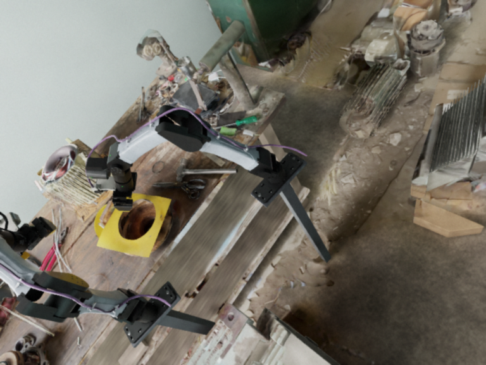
Q1. will need to grip the ribbed motor located at (364, 109), how wide is it
Use m.
A1. It measures about 0.26 metres.

Q2. depth of the yellow sheet located at (111, 230)
Use m.
A2. About 1.20 metres from the camera.

Q3. Edge to edge, how wide is the brown carton located at (460, 227) (m)?
A3. Best guess: 0.13 metres.

Q4. longest dimension the ribbed motor located at (364, 109)
Use m.
A4. Roughly 0.56 metres.

Q5. Using depth, how far is the yellow sheet located at (111, 230) from the ribbed motor located at (364, 109) (m)?
A5. Best guess: 1.64 metres.

Q6. Camera-to-ribbed motor located at (364, 109) range (m)?
A6. 2.06 metres, roughly.

